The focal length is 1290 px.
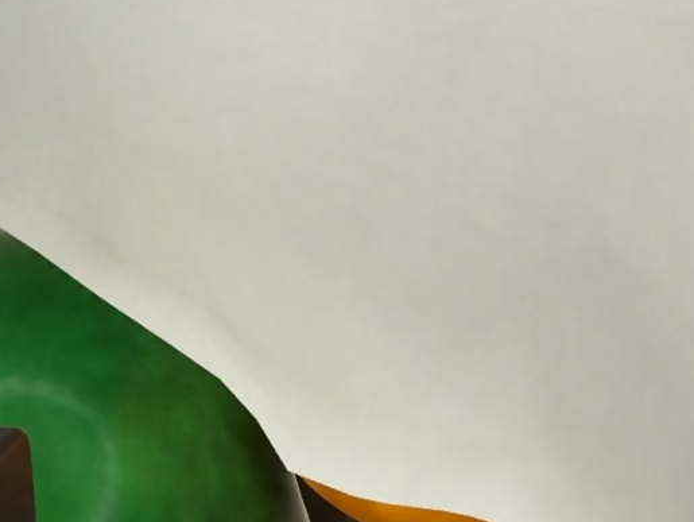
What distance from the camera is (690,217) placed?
7.7 centimetres

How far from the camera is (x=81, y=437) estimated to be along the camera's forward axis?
6.26 inches

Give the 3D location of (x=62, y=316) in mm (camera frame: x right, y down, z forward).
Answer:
(-36, 7, 168)

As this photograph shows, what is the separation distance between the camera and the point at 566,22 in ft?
0.254

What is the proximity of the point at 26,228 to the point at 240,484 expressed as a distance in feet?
0.233

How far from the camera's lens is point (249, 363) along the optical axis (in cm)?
10.3

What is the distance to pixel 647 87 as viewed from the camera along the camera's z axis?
76 mm

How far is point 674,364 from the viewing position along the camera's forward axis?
7.9 centimetres

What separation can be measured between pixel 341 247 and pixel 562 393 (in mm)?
19

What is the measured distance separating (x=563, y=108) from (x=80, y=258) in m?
0.046

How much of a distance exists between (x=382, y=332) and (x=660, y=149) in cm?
2.6

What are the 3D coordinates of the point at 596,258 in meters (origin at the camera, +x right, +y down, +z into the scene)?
(0.016, 0.000, 0.081)

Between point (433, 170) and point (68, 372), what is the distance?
0.090m

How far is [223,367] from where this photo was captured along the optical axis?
10.4 centimetres

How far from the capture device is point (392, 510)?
143mm

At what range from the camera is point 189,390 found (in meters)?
0.169

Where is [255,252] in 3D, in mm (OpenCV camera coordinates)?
(-7, -1, 97)
